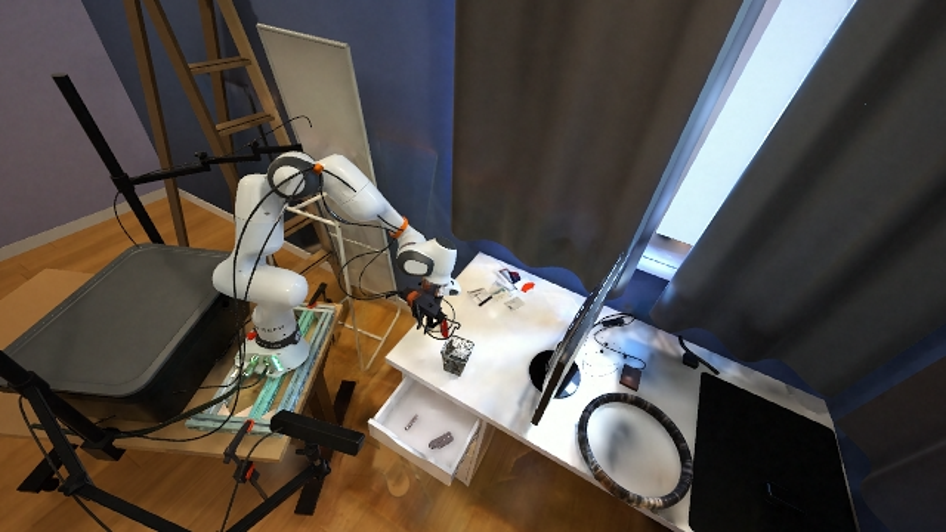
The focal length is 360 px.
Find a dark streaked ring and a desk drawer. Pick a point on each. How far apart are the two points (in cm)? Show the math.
Dark streaked ring: pixel (652, 410), depth ≈ 125.0 cm
Desk drawer: pixel (454, 417), depth ≈ 133.2 cm
Difference in the image plane ≈ 69.0 cm
Depth difference = 133.2 - 125.0 = 8.2 cm
Total distance = sqrt(difference in the image plane^2 + depth difference^2) = sqrt(69.0^2 + 8.2^2) = 69.5 cm
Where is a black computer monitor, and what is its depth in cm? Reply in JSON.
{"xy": [552, 380], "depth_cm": 93.1}
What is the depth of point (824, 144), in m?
0.907
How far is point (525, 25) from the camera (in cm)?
115.6
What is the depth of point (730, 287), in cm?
128.9
